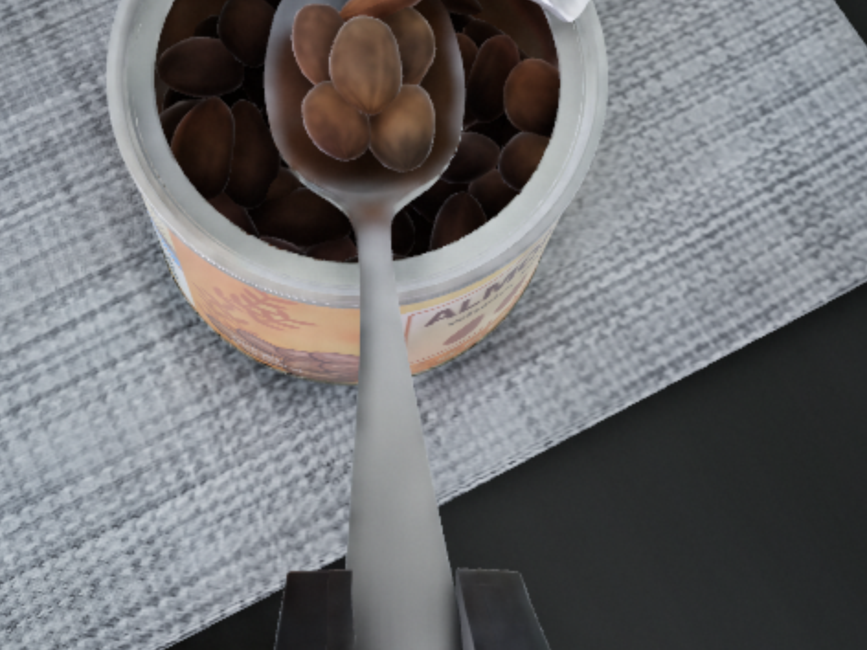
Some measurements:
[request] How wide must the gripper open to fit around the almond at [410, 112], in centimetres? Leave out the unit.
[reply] 1.1
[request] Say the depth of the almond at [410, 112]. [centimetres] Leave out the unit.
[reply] 22.1
